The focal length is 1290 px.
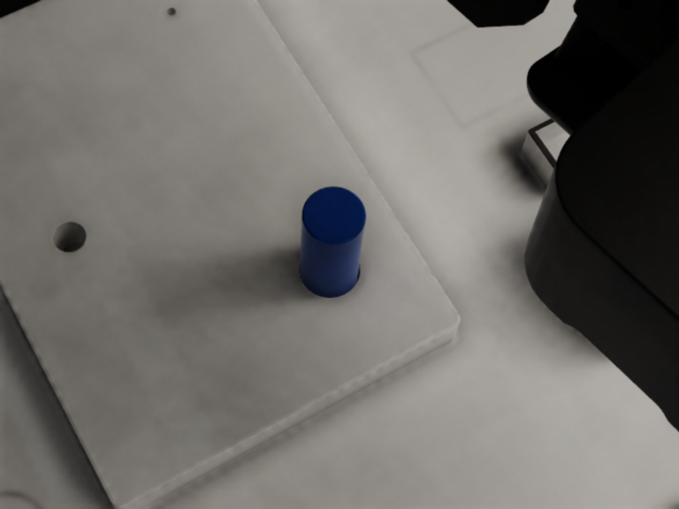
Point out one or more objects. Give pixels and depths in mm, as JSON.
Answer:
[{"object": "blue cylinder", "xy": [330, 243], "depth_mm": 321}]

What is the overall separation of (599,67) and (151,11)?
19.1 centimetres

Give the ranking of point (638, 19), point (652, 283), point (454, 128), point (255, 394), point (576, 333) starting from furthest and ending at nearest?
point (454, 128) > point (576, 333) > point (255, 394) > point (638, 19) > point (652, 283)

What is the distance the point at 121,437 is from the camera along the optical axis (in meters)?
0.336

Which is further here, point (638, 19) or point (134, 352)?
point (134, 352)

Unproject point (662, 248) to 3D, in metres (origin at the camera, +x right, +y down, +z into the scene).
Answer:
(0.040, -0.001, 0.161)

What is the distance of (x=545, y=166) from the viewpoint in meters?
0.380

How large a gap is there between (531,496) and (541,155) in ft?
0.326

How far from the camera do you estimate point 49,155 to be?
1.206 ft

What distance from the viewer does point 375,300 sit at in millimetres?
354

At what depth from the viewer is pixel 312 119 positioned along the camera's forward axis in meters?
0.376

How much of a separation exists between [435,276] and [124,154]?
3.79 inches

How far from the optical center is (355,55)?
1.316 ft

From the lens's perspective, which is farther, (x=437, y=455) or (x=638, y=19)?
(x=437, y=455)

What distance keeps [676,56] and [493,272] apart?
0.206 meters

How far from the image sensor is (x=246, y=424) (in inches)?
13.34

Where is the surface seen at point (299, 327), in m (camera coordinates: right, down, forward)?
(-0.011, 0.020, 0.350)

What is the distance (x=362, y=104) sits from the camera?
1.293ft
